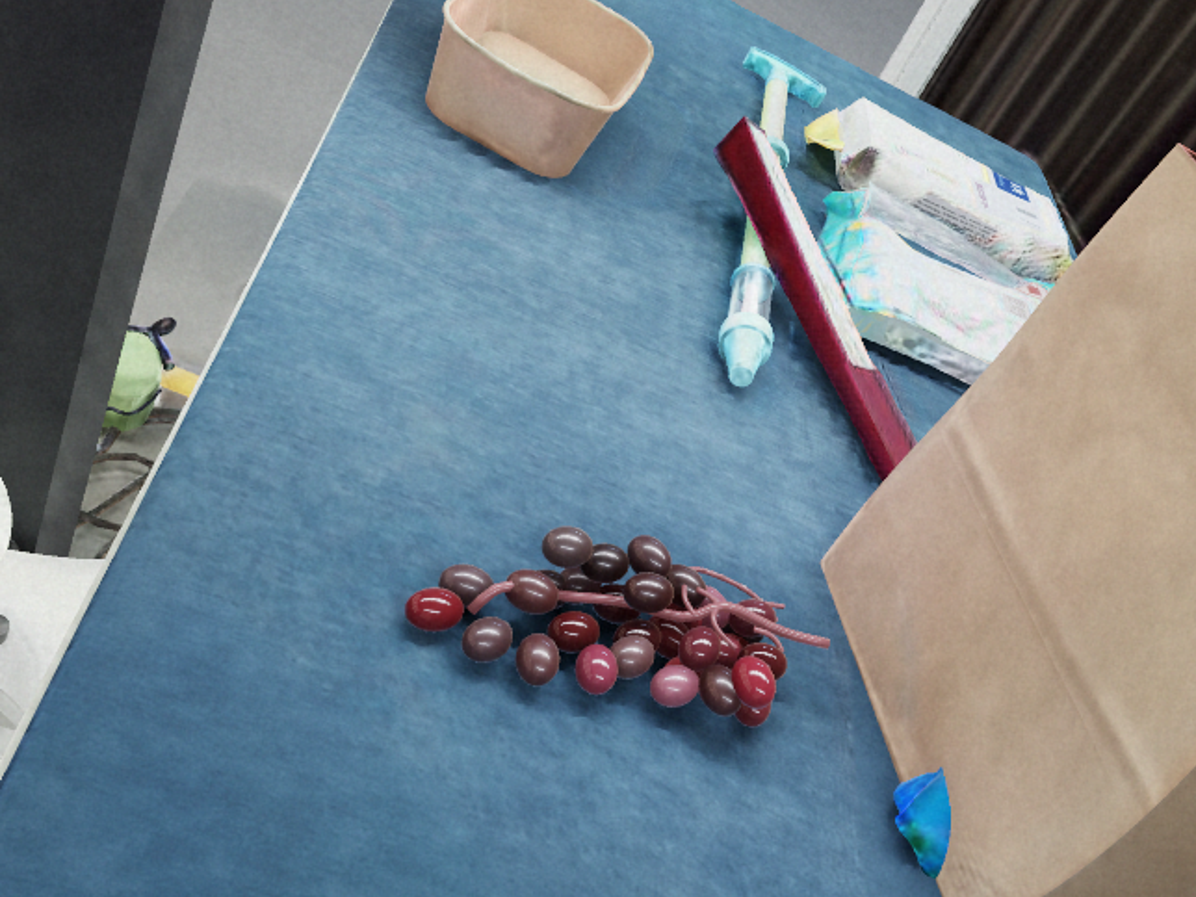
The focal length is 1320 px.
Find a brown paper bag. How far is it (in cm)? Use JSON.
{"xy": [1193, 402], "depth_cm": 47.8}
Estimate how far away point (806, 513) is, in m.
0.684
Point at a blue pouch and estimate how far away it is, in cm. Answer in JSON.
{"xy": [933, 808], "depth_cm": 54.2}
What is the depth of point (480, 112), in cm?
77.4
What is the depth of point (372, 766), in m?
0.452
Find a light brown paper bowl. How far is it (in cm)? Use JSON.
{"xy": [506, 73], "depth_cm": 75.3}
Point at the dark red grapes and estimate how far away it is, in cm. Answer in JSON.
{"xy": [715, 639], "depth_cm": 53.3}
